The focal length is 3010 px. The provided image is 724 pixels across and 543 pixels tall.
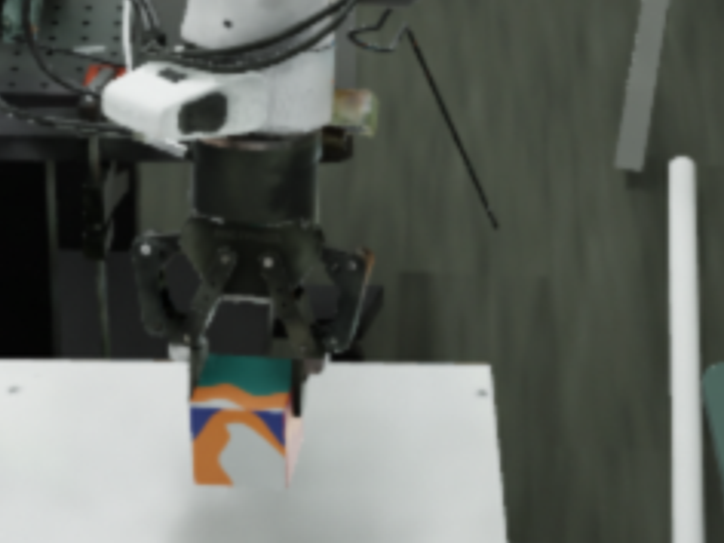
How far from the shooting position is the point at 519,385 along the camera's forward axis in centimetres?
341.7

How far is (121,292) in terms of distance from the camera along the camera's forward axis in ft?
10.518

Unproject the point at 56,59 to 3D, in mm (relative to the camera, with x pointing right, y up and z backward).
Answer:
(-241, 167, -2395)

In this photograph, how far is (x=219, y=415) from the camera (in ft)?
5.781

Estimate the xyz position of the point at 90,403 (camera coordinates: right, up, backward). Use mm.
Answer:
(-174, -85, -1939)

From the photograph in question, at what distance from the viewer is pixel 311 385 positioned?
77.24 inches

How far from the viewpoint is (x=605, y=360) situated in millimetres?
3461

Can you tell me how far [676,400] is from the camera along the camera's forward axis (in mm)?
3343

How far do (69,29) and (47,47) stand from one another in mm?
49

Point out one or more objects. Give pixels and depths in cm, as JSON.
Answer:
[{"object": "cube", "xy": [256, 394], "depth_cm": 177.0}]

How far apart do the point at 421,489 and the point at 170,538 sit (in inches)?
6.37

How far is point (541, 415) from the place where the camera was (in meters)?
3.368

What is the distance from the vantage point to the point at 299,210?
1735 millimetres
